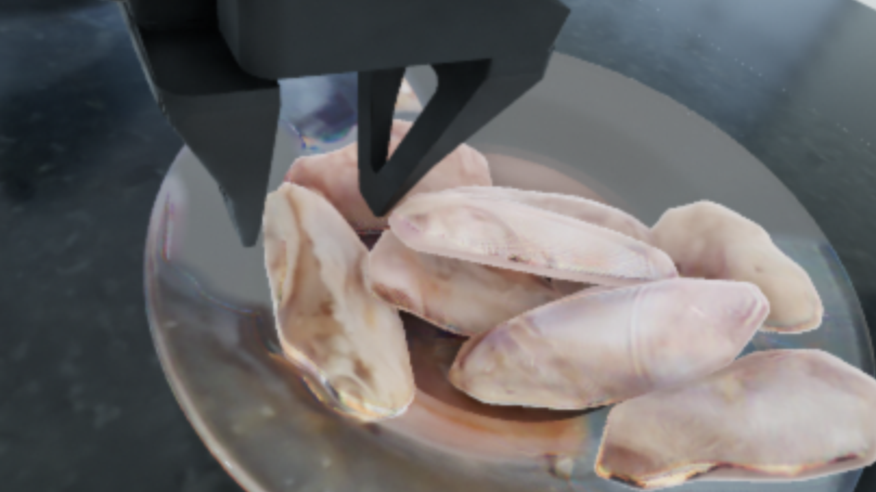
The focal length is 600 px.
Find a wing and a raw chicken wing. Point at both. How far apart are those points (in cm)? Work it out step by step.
Wing: pixel (367, 356), depth ≈ 16.5 cm
Raw chicken wing: pixel (642, 326), depth ≈ 17.2 cm
Gap in the image plane ≈ 7.9 cm
Depth gap = 17.2 - 16.5 = 0.7 cm
Total distance = √(gap in the image plane² + depth gap²) = √(7.9² + 0.7²) = 7.9 cm
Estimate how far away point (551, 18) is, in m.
0.128
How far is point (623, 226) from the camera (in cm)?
22.1
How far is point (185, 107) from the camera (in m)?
0.100
